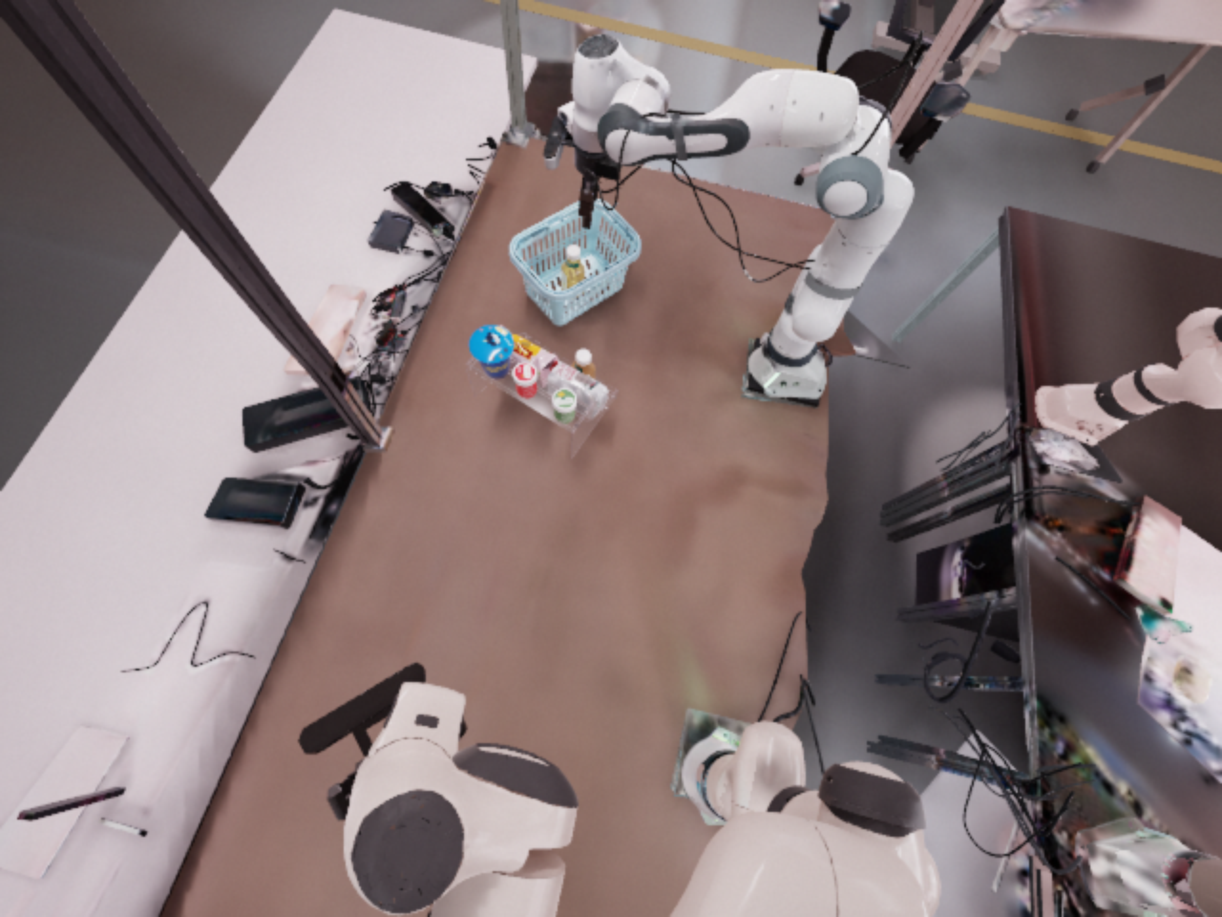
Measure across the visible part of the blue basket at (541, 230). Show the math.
True size ≈ 33.2 cm
Edges: (525, 288), (628, 225)
Apparent size = sqrt((628 - 525)^2 + (288 - 225)^2) = 121 px
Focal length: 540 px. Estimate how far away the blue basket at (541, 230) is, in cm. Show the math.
Depth = focal length * true size / apparent size = 540 * 33.2 / 121 = 148.2 cm
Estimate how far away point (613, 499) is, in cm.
139.3
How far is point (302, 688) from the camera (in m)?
1.181
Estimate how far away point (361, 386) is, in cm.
141.3
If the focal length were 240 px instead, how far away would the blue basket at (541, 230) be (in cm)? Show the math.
Depth = focal length * true size / apparent size = 240 * 33.2 / 121 = 65.9 cm
